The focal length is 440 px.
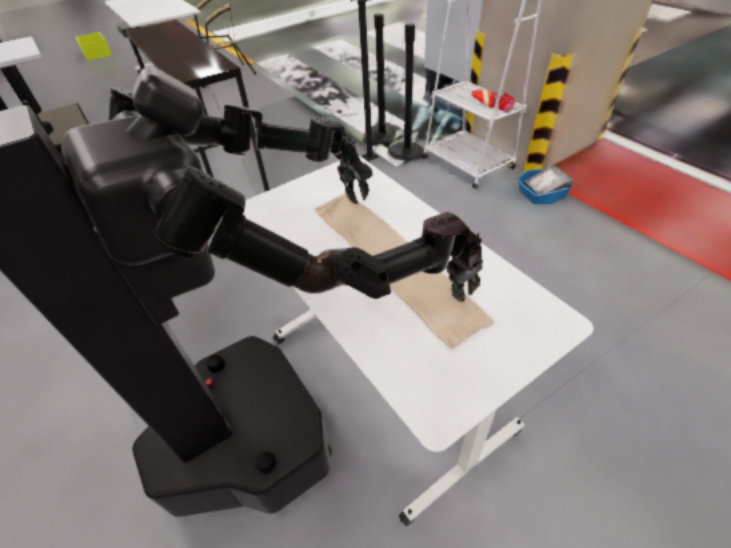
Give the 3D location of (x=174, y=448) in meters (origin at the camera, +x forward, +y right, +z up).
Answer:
(1.376, -0.610, -0.557)

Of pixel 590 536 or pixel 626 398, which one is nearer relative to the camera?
pixel 590 536

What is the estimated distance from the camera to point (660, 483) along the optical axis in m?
1.626

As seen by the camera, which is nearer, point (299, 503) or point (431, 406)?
point (431, 406)

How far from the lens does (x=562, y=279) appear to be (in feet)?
7.853

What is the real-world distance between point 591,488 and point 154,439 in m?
1.619

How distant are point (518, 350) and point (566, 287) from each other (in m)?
1.376

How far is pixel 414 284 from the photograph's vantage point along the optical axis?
4.400ft

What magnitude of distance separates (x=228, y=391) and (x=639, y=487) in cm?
159.2

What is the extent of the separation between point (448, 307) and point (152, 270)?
0.783 metres

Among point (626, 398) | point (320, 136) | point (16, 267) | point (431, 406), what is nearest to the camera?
point (16, 267)

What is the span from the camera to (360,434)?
71.68 inches

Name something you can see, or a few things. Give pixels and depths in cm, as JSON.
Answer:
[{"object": "blue bin", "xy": [554, 196], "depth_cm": 284.9}, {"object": "rack", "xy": [475, 170], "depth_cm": 305.8}]

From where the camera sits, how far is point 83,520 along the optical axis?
1.631 meters

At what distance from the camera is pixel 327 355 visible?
2.111 metres

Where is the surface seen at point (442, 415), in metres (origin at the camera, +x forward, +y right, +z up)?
(1.044, 0.185, -0.342)

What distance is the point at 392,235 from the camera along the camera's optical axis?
150.9 centimetres

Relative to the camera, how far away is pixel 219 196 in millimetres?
737
